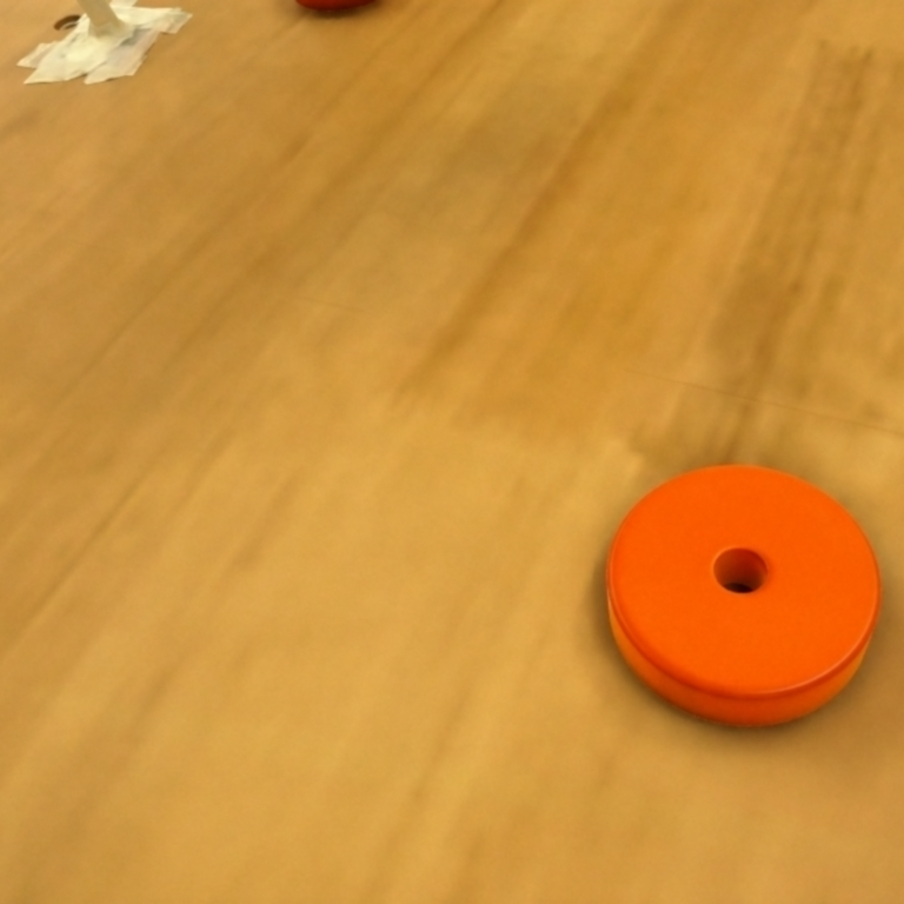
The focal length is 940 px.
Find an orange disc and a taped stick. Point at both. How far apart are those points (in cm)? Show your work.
Orange disc: pixel (810, 659), depth ≈ 12.0 cm
Taped stick: pixel (112, 38), depth ≈ 27.4 cm
Gap across the image ≈ 21.2 cm
Depth gap = 27.4 - 12.0 = 15.4 cm
Distance = √(gap across the image² + depth gap²) = √(21.2² + 15.4²) = 26.2 cm
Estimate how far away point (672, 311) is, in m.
0.18
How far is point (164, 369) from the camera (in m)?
0.19
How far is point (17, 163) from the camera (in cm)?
24.5
